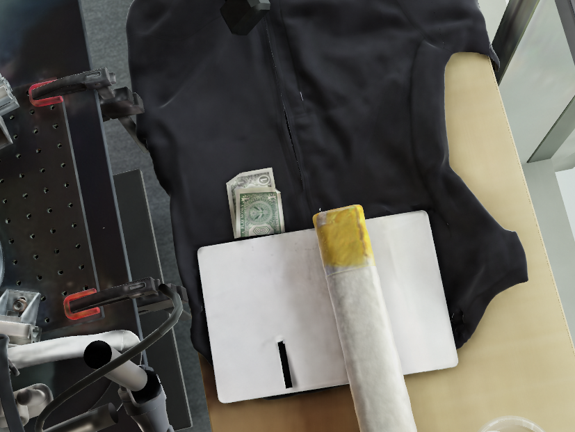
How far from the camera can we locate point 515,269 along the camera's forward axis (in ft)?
3.307

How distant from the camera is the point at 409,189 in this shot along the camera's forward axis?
109.4 centimetres

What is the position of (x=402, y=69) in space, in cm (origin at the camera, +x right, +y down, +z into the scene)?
(15.1, -19.3, 111.6)

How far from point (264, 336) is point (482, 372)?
0.901ft

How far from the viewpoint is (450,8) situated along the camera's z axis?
1146 mm

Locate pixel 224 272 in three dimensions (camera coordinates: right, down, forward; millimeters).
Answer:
(-80, 72, 1076)

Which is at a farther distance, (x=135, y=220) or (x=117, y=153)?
(x=117, y=153)

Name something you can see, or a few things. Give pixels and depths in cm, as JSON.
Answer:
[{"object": "green banknotes", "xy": [245, 190], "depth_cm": 109.3}, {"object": "long roll", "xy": [354, 252], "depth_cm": 101.4}]

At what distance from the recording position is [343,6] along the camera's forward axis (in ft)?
3.739

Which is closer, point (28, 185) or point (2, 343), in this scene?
point (2, 343)

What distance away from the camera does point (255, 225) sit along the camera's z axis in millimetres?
1084

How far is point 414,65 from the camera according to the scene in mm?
1120

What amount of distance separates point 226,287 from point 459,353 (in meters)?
0.303

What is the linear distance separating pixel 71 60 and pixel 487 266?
1.872ft

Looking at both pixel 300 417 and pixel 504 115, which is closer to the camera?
pixel 300 417

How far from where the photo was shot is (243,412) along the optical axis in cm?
106.0

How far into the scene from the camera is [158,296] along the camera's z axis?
996 millimetres

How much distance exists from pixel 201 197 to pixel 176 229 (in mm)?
52
